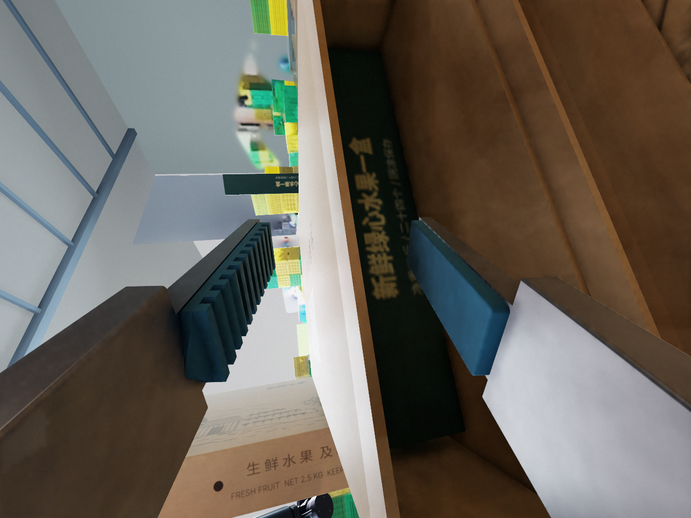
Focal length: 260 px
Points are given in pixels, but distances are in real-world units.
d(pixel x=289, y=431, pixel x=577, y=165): 0.394m.
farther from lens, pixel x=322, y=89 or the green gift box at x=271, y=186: The green gift box at x=271, y=186.
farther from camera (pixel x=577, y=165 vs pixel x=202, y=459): Pixel x=202, y=459.
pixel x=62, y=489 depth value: 0.023m.
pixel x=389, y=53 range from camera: 0.210m.
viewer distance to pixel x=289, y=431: 0.342m.
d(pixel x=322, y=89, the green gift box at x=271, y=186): 0.835m.
